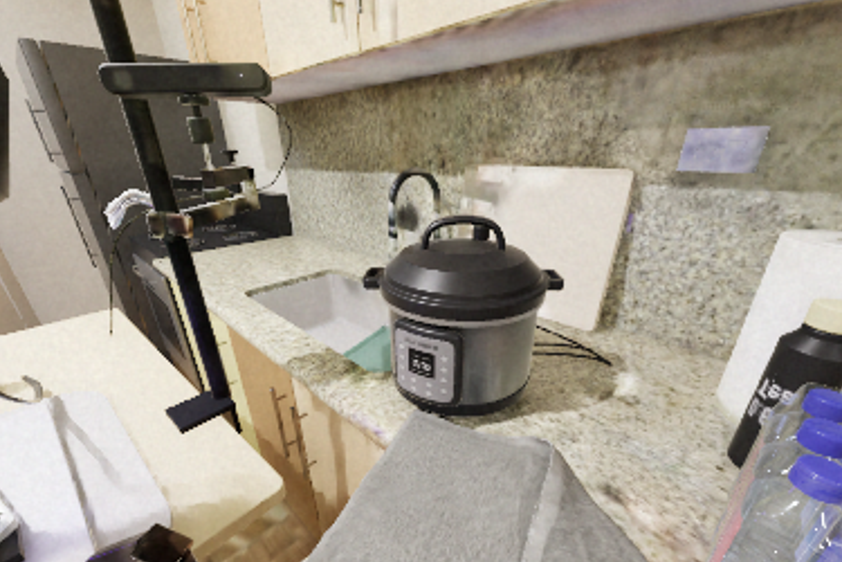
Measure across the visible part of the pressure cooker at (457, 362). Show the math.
Actual span ≈ 22.3 cm
Edges: (391, 362), (529, 364)
Span in the image = √((529 − 391)² + (364 − 362)²) = 138 px
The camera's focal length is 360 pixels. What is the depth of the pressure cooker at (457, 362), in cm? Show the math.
Depth = focal length × actual span / span in the image = 360 × 22.3 / 138 = 58.2 cm
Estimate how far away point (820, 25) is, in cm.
52.7
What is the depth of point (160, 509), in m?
0.430
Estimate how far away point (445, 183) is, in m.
1.086
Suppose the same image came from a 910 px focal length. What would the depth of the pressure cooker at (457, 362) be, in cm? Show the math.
Depth = focal length × actual span / span in the image = 910 × 22.3 / 138 = 147.1 cm
